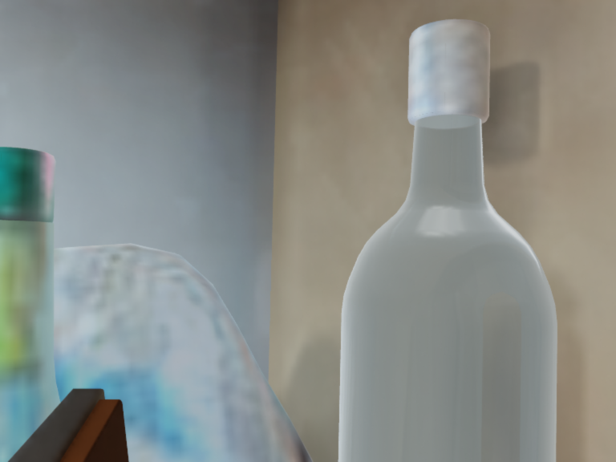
the translucent bottle near [470, 292] left-right relation to gripper: right
pixel [38, 335] offset left or right of the gripper: left 3.9in
Vertical direction from the gripper's centerline to pixel [455, 43] in wrist view: up
pixel [455, 43] left or right of hand: right
pixel [265, 432] distance (gripper tips): 6.6in
fingers to the translucent bottle near [470, 292] forward along the gripper's pointing direction: 3.8in
